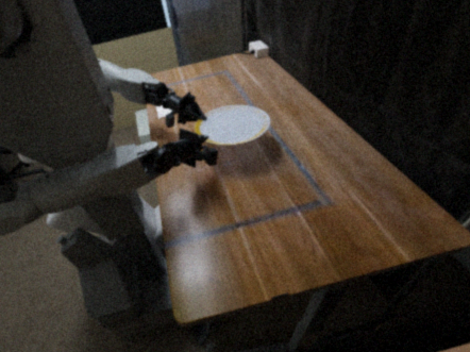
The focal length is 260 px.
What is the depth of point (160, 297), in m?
1.30
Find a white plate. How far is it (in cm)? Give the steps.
Pixel: (254, 126)
Endpoints: (194, 125), (269, 125)
Apparent size = 269 - 194 = 75 px
Actual size ~ 26.1 cm
Distance from the camera = focal length * actual size / apparent size = 260 * 26.1 / 75 = 90.5 cm
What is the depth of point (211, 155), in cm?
70.5
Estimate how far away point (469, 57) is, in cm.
55.5
